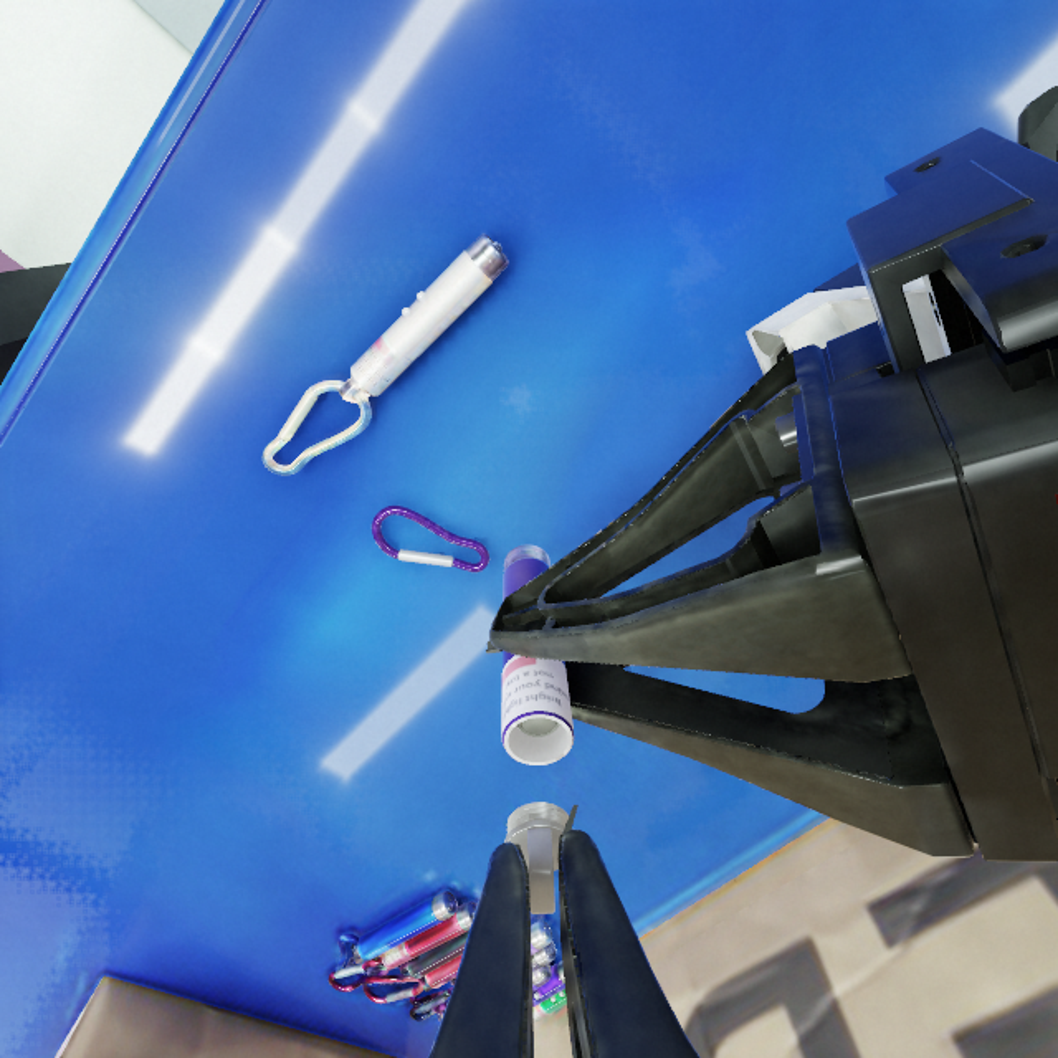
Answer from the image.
What gripper opening do I need for the white keychain flashlight located at (448,306)?
Answer: ~1.2 cm
How much does the purple carabiner clip located at (460,562) measure along its longest side?
Answer: ~4.6 cm
What's the 3D distance the white keychain flashlight located at (448,306) to the purple flashlight body tube located at (526,693)?
Answer: ~13.5 cm
Tell me the actual length of the white keychain flashlight located at (448,306).
Answer: ~6.3 cm
Can you tell how far the white keychain flashlight located at (448,306) is from the camera?
Answer: ~20.5 cm
